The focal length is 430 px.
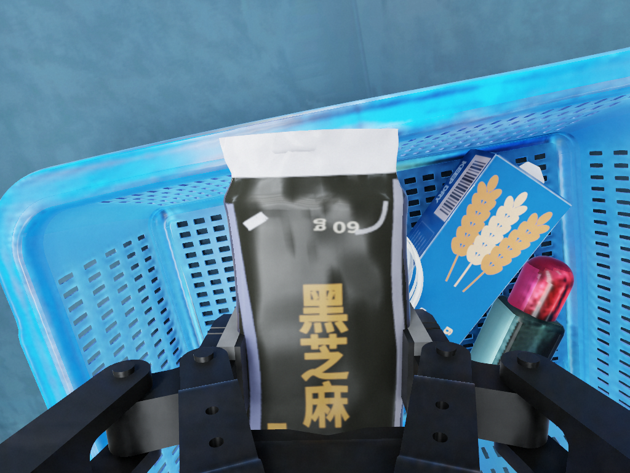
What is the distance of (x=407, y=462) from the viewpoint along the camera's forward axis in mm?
64

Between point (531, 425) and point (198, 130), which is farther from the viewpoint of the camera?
point (198, 130)

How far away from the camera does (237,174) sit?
116 millimetres

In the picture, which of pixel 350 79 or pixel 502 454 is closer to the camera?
pixel 502 454

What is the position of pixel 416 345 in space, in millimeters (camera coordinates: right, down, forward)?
(28, 29, 117)

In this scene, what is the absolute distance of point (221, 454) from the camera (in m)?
0.070

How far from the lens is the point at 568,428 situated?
85 millimetres

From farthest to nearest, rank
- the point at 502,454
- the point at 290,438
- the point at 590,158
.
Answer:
1. the point at 590,158
2. the point at 502,454
3. the point at 290,438

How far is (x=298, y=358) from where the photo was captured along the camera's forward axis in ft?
0.408

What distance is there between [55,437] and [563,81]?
0.198 metres

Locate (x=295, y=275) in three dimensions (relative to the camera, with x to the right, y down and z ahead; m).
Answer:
(-0.005, 0.011, 0.119)

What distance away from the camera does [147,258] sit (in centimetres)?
30.2

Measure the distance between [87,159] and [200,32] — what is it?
0.125 metres

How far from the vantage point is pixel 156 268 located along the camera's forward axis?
0.933ft

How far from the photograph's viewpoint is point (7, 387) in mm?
331

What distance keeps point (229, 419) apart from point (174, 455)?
9.45 inches

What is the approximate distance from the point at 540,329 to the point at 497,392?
19.3cm
